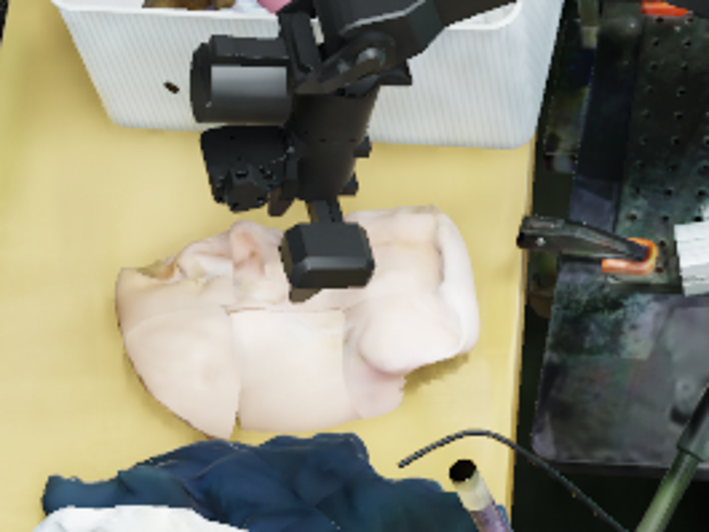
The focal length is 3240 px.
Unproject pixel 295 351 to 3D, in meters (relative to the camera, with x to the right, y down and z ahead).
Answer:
(-0.044, 0.064, 2.445)

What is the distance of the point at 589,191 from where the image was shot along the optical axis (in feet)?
8.319

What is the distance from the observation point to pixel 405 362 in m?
2.416

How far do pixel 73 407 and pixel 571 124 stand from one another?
1.503 feet

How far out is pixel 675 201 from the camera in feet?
8.201

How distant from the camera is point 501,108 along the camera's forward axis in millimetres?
2546

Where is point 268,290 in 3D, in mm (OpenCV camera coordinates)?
(-65, 18, 2493)

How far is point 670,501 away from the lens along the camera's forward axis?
2131 mm

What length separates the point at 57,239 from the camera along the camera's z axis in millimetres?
2616

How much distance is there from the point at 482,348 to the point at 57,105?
1.498 ft

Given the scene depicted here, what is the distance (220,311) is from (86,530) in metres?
0.256

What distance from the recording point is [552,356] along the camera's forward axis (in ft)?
8.019

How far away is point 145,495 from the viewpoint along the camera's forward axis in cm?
239.9

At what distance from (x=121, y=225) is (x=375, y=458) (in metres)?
0.323
